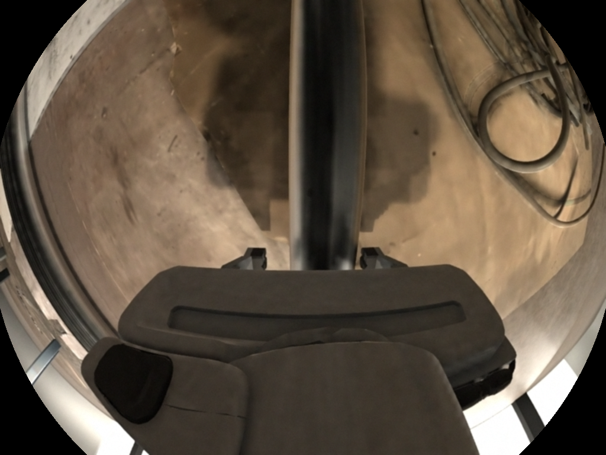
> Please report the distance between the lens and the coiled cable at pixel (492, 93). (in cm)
11.6
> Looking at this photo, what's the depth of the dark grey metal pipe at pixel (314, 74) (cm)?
10.4
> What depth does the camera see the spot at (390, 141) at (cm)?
16.3
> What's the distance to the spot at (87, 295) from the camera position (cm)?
26.5
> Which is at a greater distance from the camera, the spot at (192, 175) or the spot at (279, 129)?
spot at (192, 175)
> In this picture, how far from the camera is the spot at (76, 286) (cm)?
24.0
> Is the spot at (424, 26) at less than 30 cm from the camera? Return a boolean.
true
